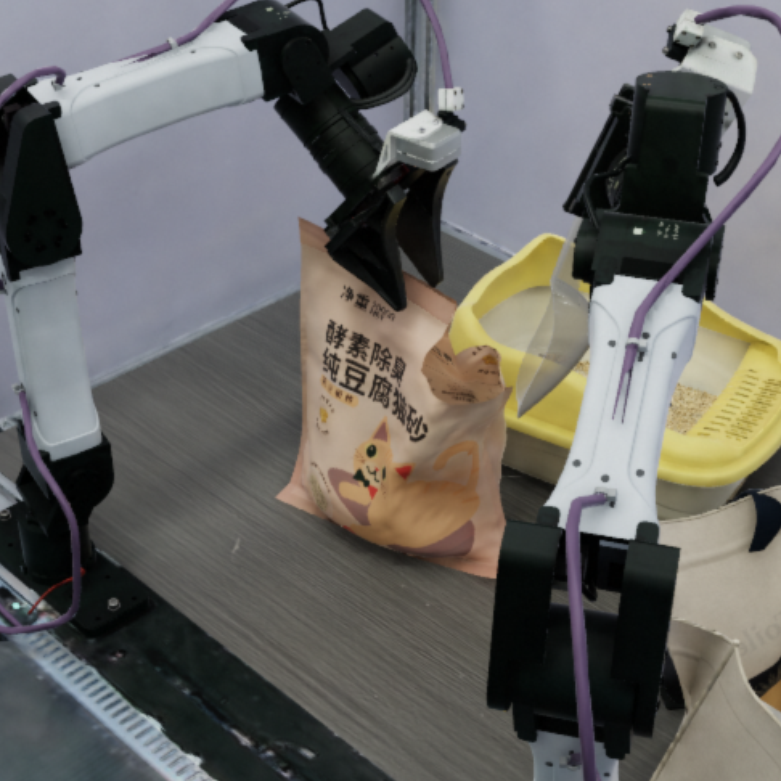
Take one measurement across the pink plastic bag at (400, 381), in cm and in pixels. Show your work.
Actual size ≈ 26.5 cm
Opposite edges: (387, 547), (409, 273)
Apparent size = √((409 − 387)² + (547 − 273)²) = 275 px
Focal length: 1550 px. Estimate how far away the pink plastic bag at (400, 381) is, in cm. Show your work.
Depth = focal length × actual size / apparent size = 1550 × 26.5 / 275 = 149.4 cm
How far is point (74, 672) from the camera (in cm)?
136.2
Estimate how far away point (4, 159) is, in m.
1.251
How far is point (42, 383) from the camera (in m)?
1.316
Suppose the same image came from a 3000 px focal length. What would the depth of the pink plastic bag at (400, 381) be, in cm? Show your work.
Depth = focal length × actual size / apparent size = 3000 × 26.5 / 275 = 289.1 cm
